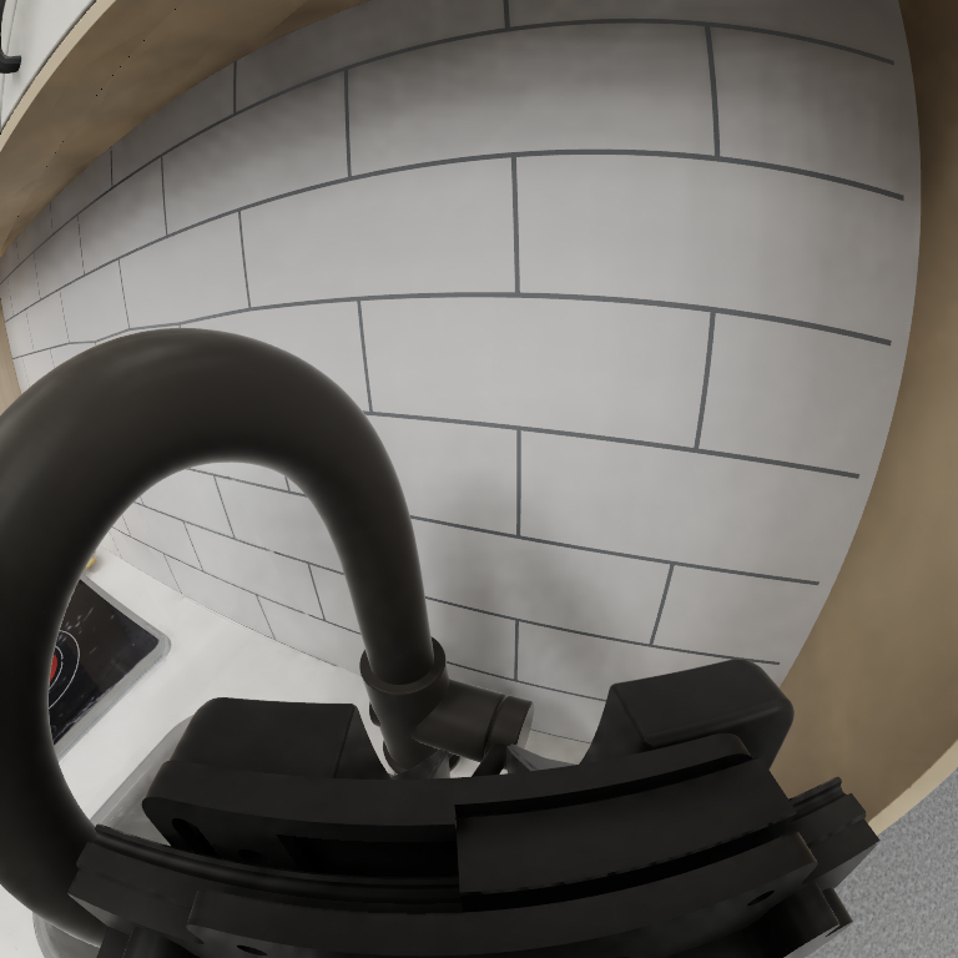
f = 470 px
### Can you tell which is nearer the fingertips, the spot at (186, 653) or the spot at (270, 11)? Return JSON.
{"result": "spot at (186, 653)"}

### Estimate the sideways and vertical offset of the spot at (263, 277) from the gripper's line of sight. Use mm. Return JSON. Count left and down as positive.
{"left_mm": 70, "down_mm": -156}

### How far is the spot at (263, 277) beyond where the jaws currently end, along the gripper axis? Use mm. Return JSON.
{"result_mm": 53}

